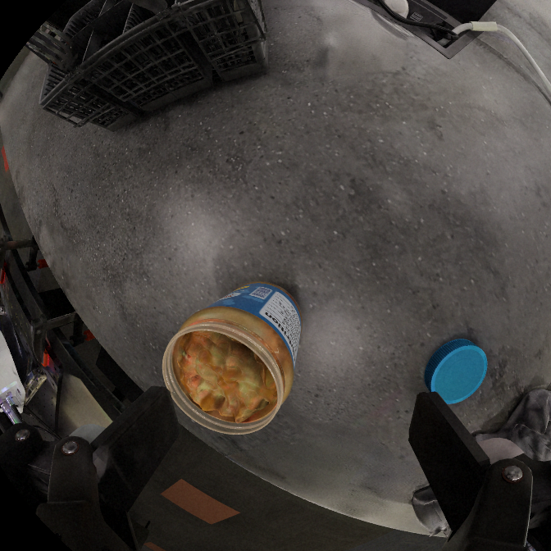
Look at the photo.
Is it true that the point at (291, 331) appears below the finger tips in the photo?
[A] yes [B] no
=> B
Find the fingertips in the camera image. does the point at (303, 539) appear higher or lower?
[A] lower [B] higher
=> A
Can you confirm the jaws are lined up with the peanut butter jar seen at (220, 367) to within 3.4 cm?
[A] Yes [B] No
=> B
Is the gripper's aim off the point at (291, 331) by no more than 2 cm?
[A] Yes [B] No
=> A
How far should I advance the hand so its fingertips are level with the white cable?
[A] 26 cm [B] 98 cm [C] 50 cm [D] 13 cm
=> D
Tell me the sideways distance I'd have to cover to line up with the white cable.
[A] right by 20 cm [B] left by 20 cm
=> A
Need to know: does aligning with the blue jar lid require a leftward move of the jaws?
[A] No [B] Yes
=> A
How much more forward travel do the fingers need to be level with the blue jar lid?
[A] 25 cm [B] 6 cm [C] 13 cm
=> C
